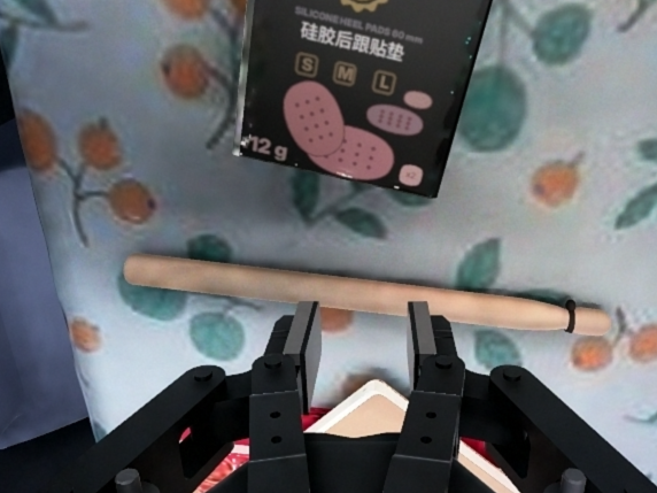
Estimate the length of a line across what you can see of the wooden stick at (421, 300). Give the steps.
Physical size ~ 23.2 cm
Edges: (124, 269), (610, 321)
Size in pixels = sqrt((610 - 124)**2 + (321 - 269)**2) = 489 px
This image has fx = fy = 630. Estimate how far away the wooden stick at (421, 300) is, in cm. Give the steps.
Depth = focal length * physical size / size in pixels = 630 * 23.2 / 489 = 29.9 cm
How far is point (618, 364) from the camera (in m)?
0.33
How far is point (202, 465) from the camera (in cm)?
16.8
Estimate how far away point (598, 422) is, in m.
0.35
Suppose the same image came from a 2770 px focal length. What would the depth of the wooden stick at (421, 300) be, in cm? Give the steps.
Depth = focal length * physical size / size in pixels = 2770 * 23.2 / 489 = 131.4 cm
